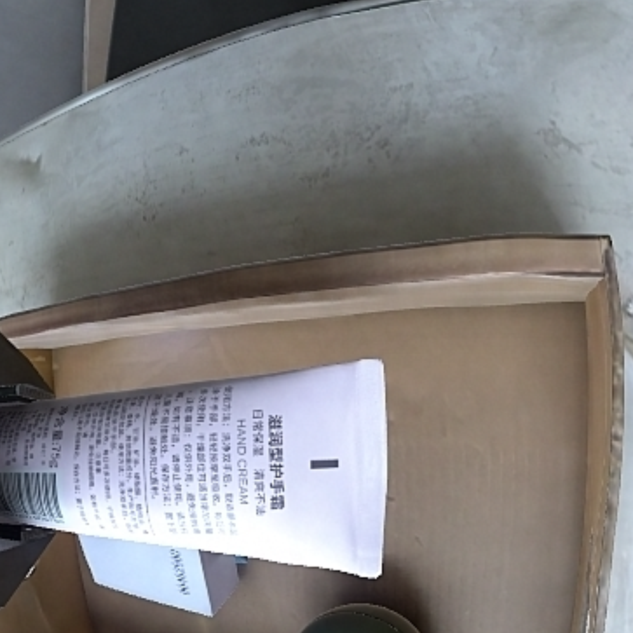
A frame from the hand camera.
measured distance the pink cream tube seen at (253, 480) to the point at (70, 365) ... 11 inches.
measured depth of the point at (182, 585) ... 10 inches.
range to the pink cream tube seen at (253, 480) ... 5 inches.
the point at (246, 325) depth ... 12 inches.
